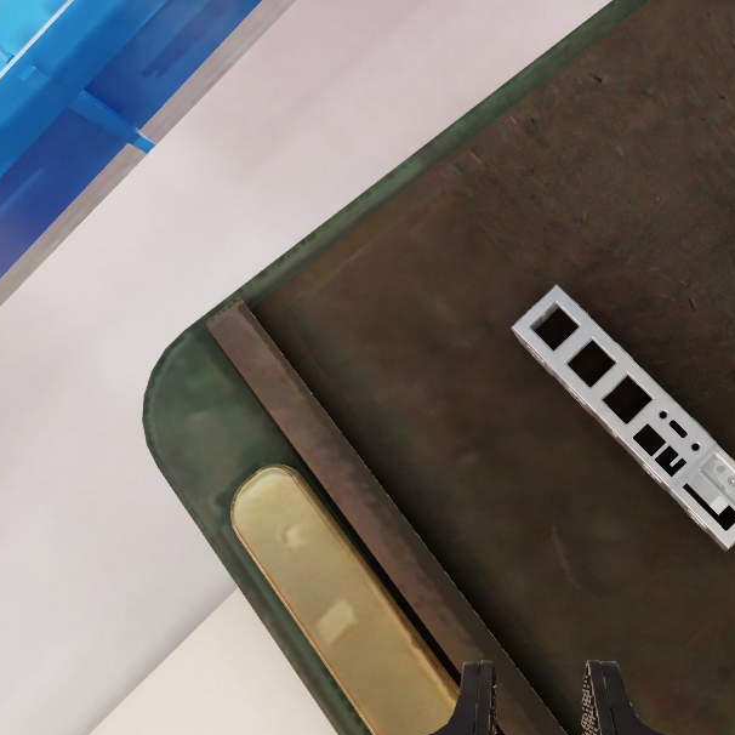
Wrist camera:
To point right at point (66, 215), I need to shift 107 mm to the left and 70 mm up.
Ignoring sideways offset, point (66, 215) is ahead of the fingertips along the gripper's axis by 97 mm.
